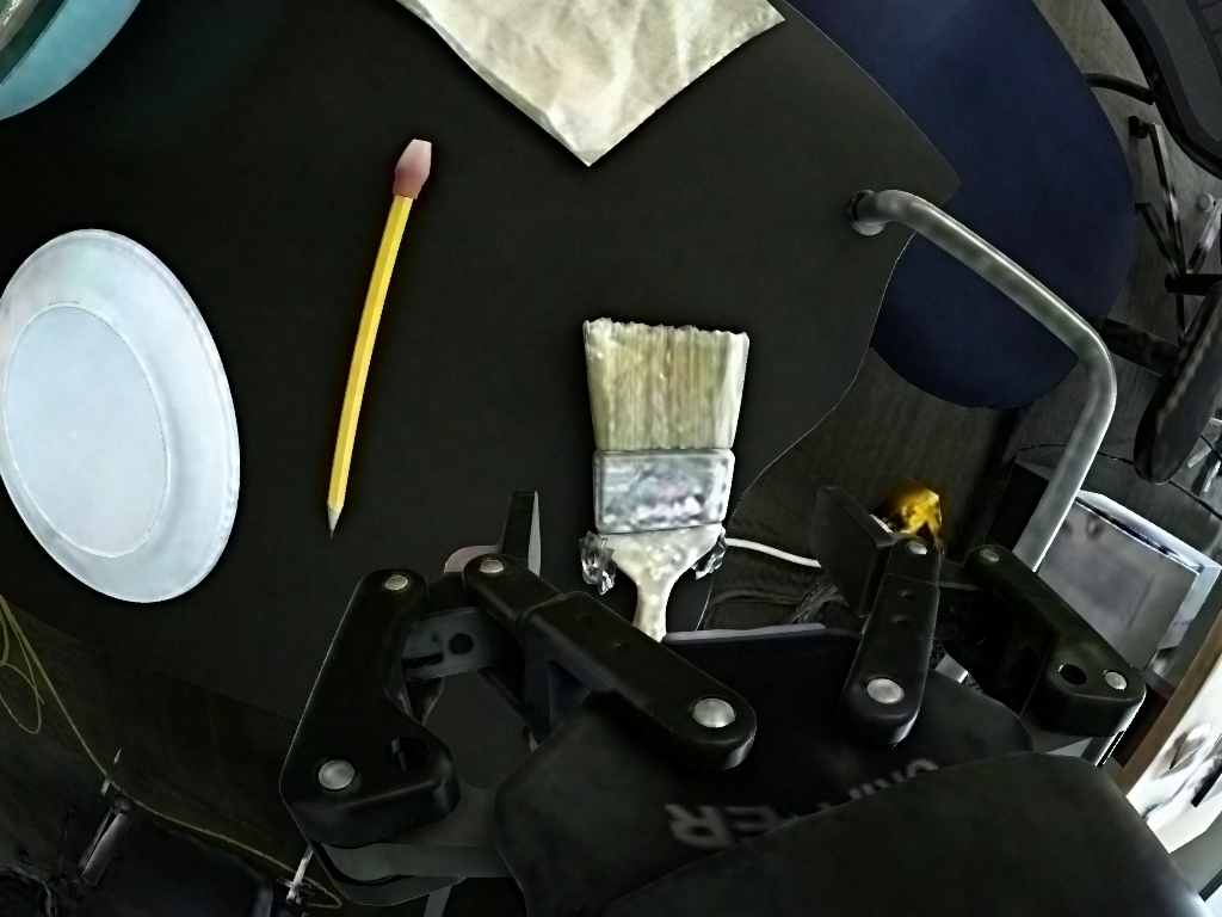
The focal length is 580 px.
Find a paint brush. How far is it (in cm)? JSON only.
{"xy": [664, 497], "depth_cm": 22.2}
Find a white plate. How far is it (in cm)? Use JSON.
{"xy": [148, 428], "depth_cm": 19.5}
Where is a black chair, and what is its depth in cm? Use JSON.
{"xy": [1198, 287], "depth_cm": 75.9}
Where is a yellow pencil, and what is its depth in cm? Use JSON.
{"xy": [411, 179], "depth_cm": 17.8}
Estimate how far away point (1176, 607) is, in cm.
57.1
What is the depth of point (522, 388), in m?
0.22
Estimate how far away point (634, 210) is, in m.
0.20
